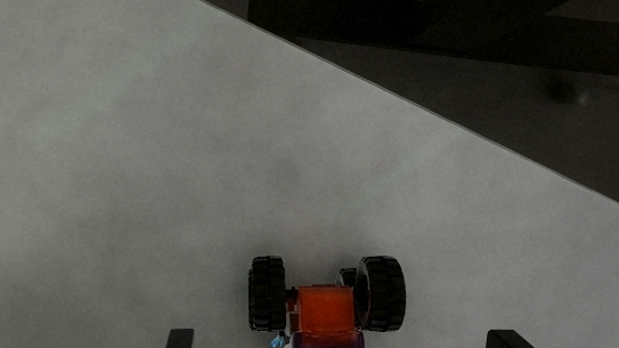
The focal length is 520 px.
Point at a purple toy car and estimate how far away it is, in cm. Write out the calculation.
Location: (341, 305)
Edge pixels: (248, 323), (402, 323)
Size in pixels = 402 - 248 = 154 px
Actual size ≈ 5.3 cm
Distance = focal length × actual size / size in pixels = 520 × 5.3 / 154 = 17.9 cm
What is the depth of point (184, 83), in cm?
23.1
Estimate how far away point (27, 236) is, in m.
0.240
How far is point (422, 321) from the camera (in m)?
0.244
